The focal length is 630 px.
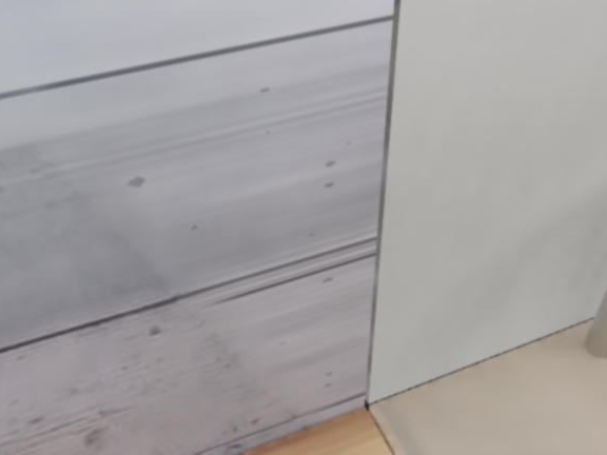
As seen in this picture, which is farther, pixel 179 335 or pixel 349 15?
pixel 179 335

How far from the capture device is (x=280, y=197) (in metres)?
0.21

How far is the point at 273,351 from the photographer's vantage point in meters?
0.27

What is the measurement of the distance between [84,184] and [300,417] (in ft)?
0.57

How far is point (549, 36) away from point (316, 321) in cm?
14.0

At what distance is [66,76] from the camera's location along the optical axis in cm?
16.2

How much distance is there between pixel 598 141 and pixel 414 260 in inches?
3.60

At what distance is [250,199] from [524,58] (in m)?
0.11

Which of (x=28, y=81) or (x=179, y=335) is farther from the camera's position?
(x=179, y=335)

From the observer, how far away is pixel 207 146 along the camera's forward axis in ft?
0.63

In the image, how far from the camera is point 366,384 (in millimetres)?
322

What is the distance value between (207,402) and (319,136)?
13.3 centimetres

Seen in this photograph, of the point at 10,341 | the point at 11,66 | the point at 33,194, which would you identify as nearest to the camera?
the point at 11,66

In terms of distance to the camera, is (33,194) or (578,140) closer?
(33,194)

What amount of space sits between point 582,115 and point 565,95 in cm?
1.7

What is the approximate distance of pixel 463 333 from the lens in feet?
1.05

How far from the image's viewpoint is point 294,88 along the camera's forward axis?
191 mm

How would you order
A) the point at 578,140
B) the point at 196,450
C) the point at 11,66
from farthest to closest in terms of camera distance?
1. the point at 196,450
2. the point at 578,140
3. the point at 11,66

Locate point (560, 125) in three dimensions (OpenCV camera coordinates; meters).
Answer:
(0.101, -0.040, 0.250)

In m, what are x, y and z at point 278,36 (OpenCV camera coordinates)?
(-0.007, -0.054, 0.178)

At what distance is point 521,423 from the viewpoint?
0.32 meters

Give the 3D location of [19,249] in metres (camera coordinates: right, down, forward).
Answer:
(-0.085, 0.006, 0.188)

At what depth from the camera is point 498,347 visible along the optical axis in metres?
0.34
